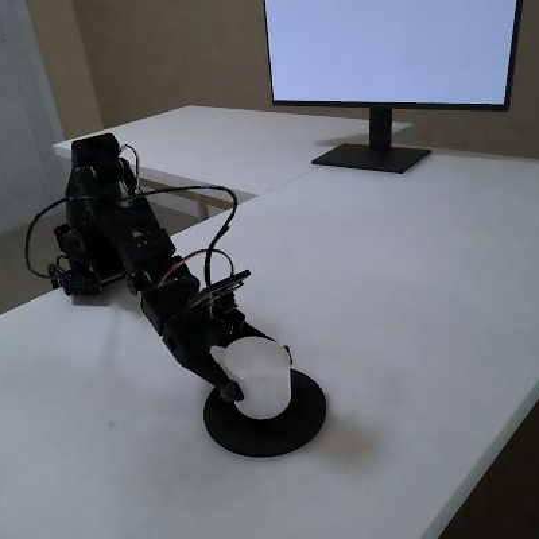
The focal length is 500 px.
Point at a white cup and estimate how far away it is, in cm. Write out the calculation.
Pixel: (260, 367)
Edges: (255, 337), (259, 418)
Size in pixels = √((259 - 255)² + (418 - 337)²) = 81 px
Physical size ≈ 7.7 cm
Depth = focal length × physical size / size in pixels = 500 × 7.7 / 81 = 47.5 cm
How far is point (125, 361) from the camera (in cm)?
59.3
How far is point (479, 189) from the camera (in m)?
0.908
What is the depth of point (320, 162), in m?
1.140
